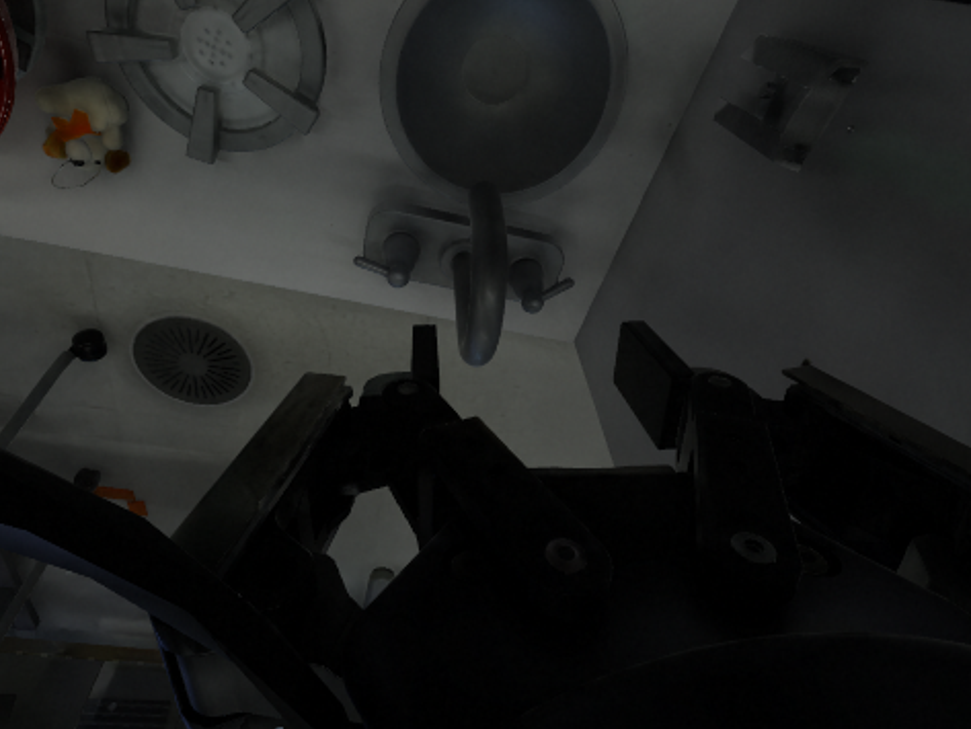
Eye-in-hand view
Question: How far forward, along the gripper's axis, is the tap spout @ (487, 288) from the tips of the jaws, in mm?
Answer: 101 millimeters

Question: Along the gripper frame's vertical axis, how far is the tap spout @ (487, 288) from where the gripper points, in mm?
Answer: down 15 millimeters

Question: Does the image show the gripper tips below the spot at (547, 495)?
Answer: no

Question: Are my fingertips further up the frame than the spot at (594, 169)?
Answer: no

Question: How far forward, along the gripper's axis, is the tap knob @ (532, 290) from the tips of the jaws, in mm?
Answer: 218 millimeters

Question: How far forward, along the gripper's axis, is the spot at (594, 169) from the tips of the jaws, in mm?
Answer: 254 millimeters

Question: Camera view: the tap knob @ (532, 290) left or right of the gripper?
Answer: right

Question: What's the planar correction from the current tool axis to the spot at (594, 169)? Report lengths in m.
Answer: right 0.095 meters; up 0.024 meters

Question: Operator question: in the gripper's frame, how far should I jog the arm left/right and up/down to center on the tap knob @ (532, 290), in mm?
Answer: right 48 millimeters; down 57 millimeters

